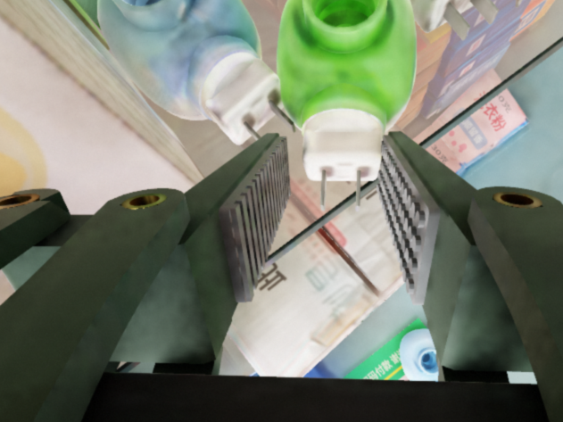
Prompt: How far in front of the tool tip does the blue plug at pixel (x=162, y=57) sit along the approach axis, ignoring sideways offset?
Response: 0.9 centimeters.

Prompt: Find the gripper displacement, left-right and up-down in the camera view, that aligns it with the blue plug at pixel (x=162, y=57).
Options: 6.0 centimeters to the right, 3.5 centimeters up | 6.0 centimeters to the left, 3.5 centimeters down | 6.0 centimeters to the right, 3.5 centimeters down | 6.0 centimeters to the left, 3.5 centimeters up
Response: 6.0 centimeters to the left, 3.5 centimeters up

